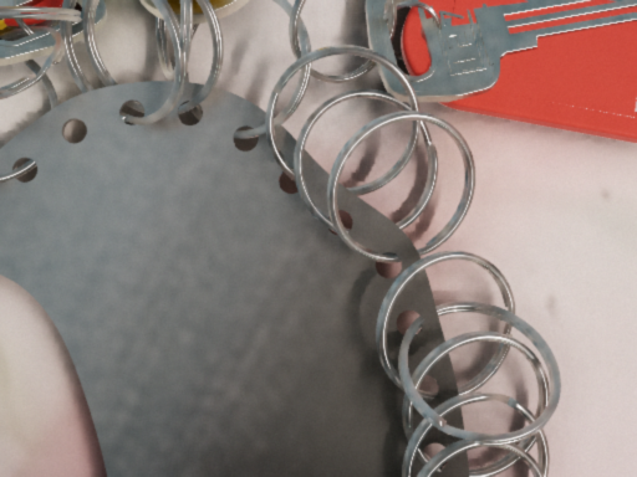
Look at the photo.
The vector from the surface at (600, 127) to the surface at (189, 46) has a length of 6 cm.
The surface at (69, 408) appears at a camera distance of 11 cm.
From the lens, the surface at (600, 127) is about 10 cm away.
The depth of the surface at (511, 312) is 10 cm.
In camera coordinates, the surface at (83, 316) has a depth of 10 cm.
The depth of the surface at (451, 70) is 10 cm.
